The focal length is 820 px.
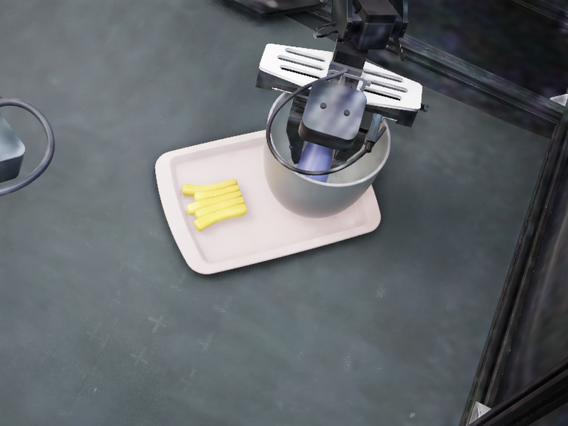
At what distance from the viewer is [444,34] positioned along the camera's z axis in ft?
3.409

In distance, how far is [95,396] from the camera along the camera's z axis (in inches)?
29.42

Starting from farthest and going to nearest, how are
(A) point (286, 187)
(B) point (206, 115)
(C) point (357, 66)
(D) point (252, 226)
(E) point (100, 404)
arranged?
1. (B) point (206, 115)
2. (D) point (252, 226)
3. (A) point (286, 187)
4. (E) point (100, 404)
5. (C) point (357, 66)

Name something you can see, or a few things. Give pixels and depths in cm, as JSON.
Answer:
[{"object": "yellow fries", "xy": [217, 197], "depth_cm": 85.3}]

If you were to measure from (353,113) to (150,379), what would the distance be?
1.032 ft

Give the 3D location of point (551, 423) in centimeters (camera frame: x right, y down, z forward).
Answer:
(23.4, 18.4, 71.5)

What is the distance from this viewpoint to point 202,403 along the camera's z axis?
0.761 metres

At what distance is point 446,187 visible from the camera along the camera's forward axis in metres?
0.925

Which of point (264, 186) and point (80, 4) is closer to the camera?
point (264, 186)

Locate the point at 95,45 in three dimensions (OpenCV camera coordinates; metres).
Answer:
(-0.217, -0.192, 0.936)

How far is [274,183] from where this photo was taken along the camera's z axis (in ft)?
2.669

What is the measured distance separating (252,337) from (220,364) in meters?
0.042

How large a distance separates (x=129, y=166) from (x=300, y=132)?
0.876 feet

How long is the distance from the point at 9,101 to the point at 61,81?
335mm

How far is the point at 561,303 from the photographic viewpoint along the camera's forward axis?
79.0 cm

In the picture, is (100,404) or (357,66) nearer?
(357,66)

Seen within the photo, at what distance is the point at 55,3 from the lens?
95.6cm

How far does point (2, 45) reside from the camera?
0.915m
